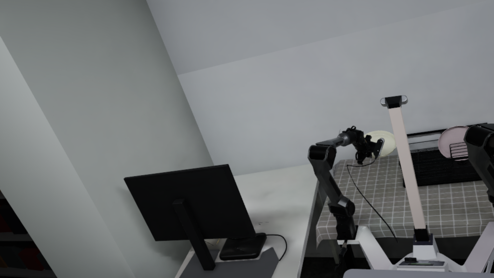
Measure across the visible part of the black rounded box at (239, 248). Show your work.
Physical size ~ 20.2 cm
Edges: (221, 250), (262, 246)
Size in the image = sqrt((262 - 221)**2 + (250 - 246)**2) = 41 px
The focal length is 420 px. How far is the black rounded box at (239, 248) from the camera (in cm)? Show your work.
Distance from the camera = focal length * physical size / size in the image = 420 * 20.2 / 41 = 206.9 cm
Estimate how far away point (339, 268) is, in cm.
269.5
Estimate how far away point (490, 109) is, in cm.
198.9
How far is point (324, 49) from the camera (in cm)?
214.8
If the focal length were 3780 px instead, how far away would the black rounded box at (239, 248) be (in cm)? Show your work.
Distance from the camera = focal length * physical size / size in the image = 3780 * 20.2 / 41 = 1862.3 cm
